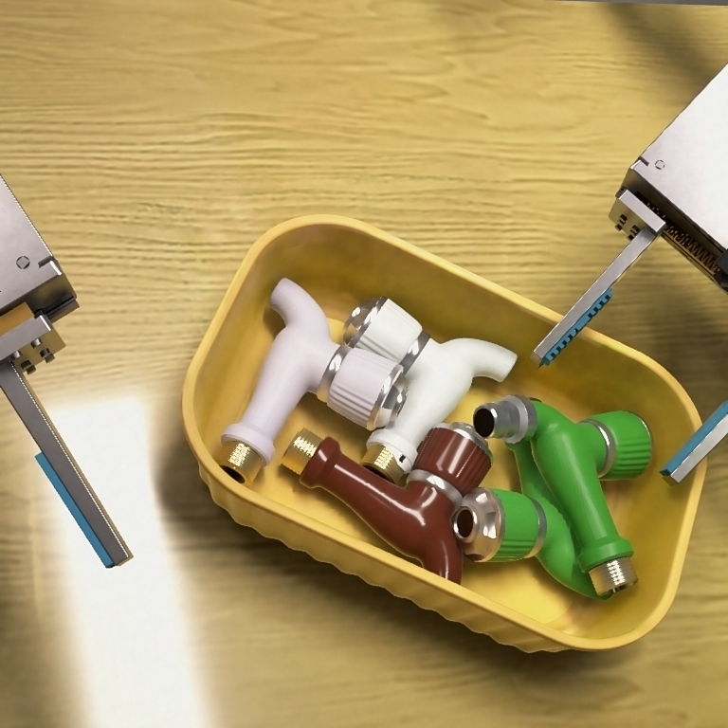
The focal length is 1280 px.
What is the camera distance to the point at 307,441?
608mm

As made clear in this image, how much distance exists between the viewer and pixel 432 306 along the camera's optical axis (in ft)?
2.147

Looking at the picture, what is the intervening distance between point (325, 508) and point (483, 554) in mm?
80

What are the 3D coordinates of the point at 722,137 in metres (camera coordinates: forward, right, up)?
(0.605, 0.170, 0.107)

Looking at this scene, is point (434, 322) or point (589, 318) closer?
point (589, 318)

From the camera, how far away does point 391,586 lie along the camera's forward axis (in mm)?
598

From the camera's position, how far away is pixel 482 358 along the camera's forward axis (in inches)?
25.67

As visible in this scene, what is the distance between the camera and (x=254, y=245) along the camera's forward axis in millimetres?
604

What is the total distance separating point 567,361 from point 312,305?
0.438 ft

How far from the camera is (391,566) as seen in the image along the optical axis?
552 millimetres

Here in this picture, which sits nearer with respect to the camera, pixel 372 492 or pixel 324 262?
pixel 372 492

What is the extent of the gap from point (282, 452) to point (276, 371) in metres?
0.043

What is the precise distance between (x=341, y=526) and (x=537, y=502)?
95mm

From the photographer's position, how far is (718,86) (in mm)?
609

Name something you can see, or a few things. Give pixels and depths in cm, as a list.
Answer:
- green faucet (603, 452): 62.7 cm
- brown faucet (449, 469): 60.9 cm
- pale lavender faucet (248, 450): 59.4 cm

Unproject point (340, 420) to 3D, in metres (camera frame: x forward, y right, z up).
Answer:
(0.644, -0.012, -0.028)

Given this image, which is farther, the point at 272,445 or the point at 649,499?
the point at 649,499

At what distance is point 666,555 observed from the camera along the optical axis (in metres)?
0.598
